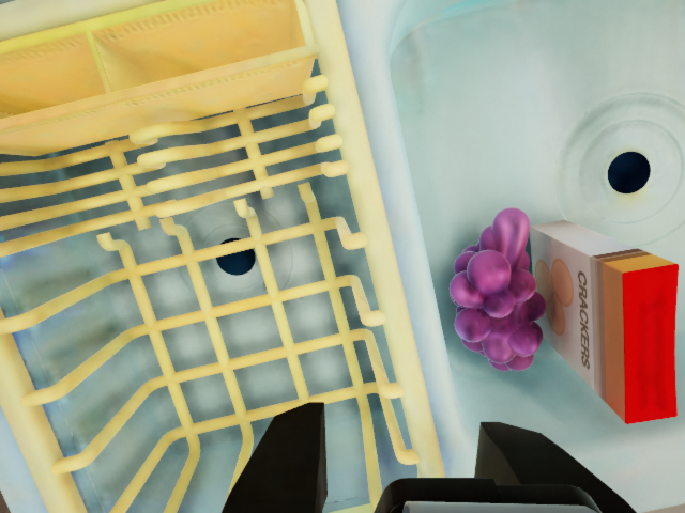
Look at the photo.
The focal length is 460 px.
depth excess of the point at (164, 398) over the purple grapes at (496, 293): 0.04 m
the yellow dish rack at (130, 66) distance from lens: 0.14 m
the point at (278, 373) rearward offset from the point at (228, 28): 0.07 m
spatial distance the yellow dish rack at (130, 66) to the purple grapes at (496, 293): 0.14 m
depth to the point at (243, 211): 0.17 m
greater camera distance (the point at (168, 2), the point at (575, 359)): the point at (575, 359)
